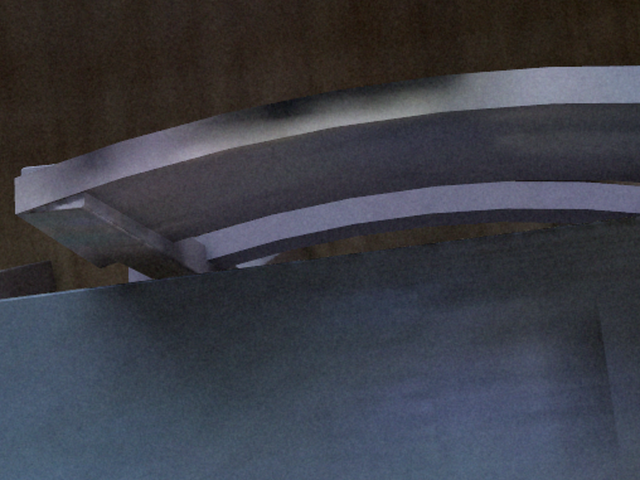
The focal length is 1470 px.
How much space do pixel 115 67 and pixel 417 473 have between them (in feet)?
2.995

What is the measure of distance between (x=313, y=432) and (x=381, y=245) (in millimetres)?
773

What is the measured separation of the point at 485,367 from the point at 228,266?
27.1 centimetres

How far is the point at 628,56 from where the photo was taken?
1.582m

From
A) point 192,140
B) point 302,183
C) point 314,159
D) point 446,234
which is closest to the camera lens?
point 192,140

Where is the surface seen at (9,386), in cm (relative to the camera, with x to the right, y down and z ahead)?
(-17.9, 8.4, 85.1)

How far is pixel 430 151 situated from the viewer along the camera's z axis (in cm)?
80.2

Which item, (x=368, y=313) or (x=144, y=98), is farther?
(x=144, y=98)

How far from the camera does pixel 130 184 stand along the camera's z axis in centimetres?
74.6

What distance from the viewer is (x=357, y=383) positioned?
0.833 meters

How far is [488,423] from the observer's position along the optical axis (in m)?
0.825

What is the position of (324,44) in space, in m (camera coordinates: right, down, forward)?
(0.005, -0.214, 1.613)

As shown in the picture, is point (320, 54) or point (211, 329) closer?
point (211, 329)

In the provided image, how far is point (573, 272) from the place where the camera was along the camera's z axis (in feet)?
2.705

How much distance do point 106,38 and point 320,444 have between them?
90.4 centimetres

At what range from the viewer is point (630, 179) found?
87.8 centimetres

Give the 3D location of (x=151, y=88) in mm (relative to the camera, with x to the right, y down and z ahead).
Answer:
(-186, -167, 1628)

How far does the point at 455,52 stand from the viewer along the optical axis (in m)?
1.599

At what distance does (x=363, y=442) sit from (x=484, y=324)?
0.095 m

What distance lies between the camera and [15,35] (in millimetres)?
1646

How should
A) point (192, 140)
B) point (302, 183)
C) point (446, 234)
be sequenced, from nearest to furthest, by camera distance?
point (192, 140), point (302, 183), point (446, 234)

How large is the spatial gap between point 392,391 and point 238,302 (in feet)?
0.331
